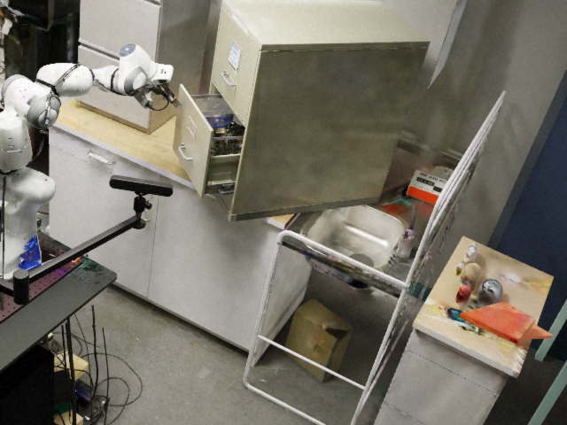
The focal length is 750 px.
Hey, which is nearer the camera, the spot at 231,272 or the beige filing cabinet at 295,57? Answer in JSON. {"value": "beige filing cabinet at 295,57"}
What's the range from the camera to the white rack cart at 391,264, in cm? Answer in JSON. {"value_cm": 297}
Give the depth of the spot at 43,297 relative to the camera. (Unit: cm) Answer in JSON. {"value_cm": 270}
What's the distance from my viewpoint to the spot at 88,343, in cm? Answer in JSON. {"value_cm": 352}
